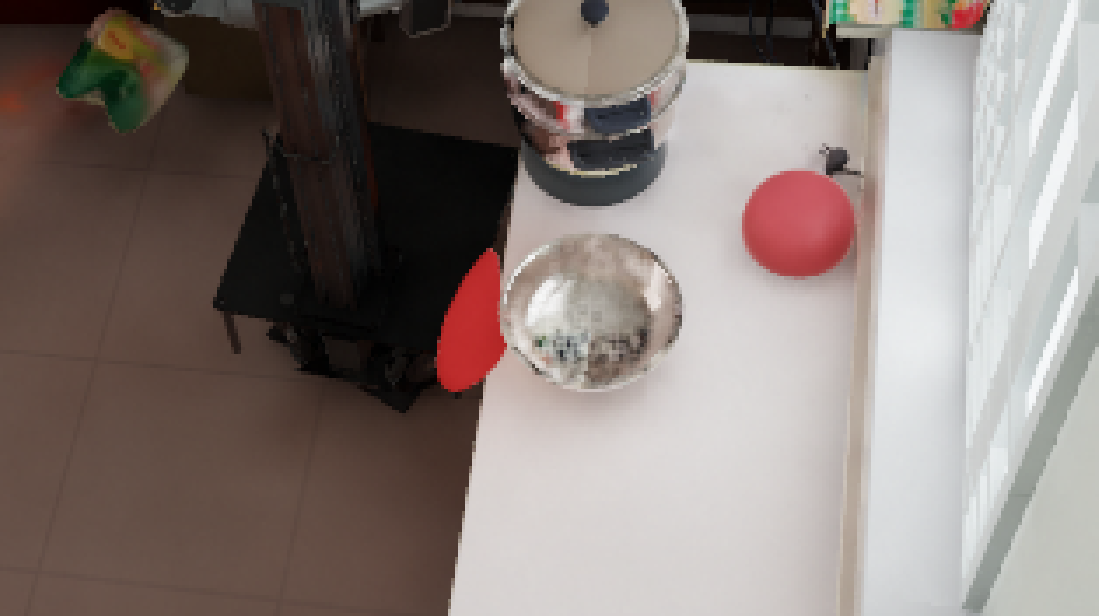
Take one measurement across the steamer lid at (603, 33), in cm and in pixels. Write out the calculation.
Physical span ≈ 27.5 cm
Edge pixels: (507, 33), (681, 33)
Apparent span = 681 - 507 = 174 px
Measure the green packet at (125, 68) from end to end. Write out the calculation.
Physical span ≈ 19.5 cm
Edge pixels: (104, 104), (151, 28)
Apparent span = √((151 - 104)² + (104 - 28)²) = 89 px
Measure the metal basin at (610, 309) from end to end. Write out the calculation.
Physical span ≈ 28.8 cm
Edge pixels: (500, 313), (681, 313)
Apparent span = 681 - 500 = 181 px
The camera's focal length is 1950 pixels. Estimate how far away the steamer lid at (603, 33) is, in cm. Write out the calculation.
Depth = focal length · physical span / apparent span = 1950 · 27.5 / 174 = 308.2 cm
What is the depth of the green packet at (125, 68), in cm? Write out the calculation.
Depth = focal length · physical span / apparent span = 1950 · 19.5 / 89 = 427.2 cm
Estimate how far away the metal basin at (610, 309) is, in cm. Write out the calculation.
Depth = focal length · physical span / apparent span = 1950 · 28.8 / 181 = 310.3 cm
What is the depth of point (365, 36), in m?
4.287
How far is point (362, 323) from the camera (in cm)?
373.6
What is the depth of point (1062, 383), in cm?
212.0
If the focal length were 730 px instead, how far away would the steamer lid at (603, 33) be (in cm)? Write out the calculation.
Depth = focal length · physical span / apparent span = 730 · 27.5 / 174 = 115.4 cm
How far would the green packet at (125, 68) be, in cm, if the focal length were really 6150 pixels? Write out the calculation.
Depth = focal length · physical span / apparent span = 6150 · 19.5 / 89 = 1347.5 cm
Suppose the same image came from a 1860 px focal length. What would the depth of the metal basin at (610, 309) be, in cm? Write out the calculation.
Depth = focal length · physical span / apparent span = 1860 · 28.8 / 181 = 296.0 cm
